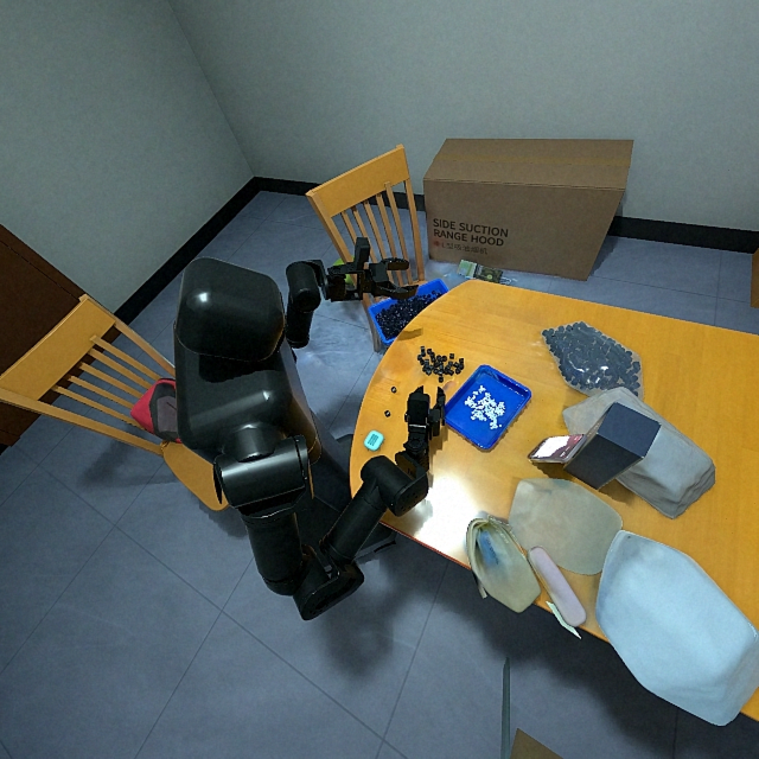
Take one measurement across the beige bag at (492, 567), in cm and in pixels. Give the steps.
Physical size ~ 11.8 cm
Edges: (474, 576), (524, 553)
Apparent size = sqrt((524 - 474)**2 + (576 - 553)**2) = 55 px
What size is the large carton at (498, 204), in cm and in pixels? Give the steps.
Physical size ~ 97.2 cm
Edges: (424, 200), (616, 211)
Apparent size = sqrt((616 - 424)**2 + (211 - 200)**2) = 192 px
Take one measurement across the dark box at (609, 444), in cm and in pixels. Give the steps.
Physical size ~ 11.1 cm
Edges: (588, 430), (636, 463)
Apparent size = sqrt((636 - 588)**2 + (463 - 430)**2) = 58 px
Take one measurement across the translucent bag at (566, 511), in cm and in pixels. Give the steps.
Physical size ~ 17.0 cm
Edges: (548, 552), (579, 485)
Apparent size = sqrt((579 - 548)**2 + (552 - 485)**2) = 74 px
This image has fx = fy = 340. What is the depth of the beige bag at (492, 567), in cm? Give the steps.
Distance = focal length * physical size / apparent size = 340 * 11.8 / 55 = 72.9 cm
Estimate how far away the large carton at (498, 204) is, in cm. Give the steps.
Distance = focal length * physical size / apparent size = 340 * 97.2 / 192 = 172.1 cm
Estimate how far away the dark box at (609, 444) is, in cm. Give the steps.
Distance = focal length * physical size / apparent size = 340 * 11.1 / 58 = 65.1 cm
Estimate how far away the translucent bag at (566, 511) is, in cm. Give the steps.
Distance = focal length * physical size / apparent size = 340 * 17.0 / 74 = 78.1 cm
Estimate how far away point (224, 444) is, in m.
0.56
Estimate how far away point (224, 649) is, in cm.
142.4
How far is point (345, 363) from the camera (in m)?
2.06
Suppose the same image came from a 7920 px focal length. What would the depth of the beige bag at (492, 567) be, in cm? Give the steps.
Distance = focal length * physical size / apparent size = 7920 * 11.8 / 55 = 1699.2 cm
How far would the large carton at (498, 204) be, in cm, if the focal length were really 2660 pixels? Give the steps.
Distance = focal length * physical size / apparent size = 2660 * 97.2 / 192 = 1346.6 cm
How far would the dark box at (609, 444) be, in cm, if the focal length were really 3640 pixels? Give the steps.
Distance = focal length * physical size / apparent size = 3640 * 11.1 / 58 = 696.6 cm
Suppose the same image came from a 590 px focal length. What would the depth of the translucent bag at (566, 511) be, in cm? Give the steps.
Distance = focal length * physical size / apparent size = 590 * 17.0 / 74 = 135.5 cm
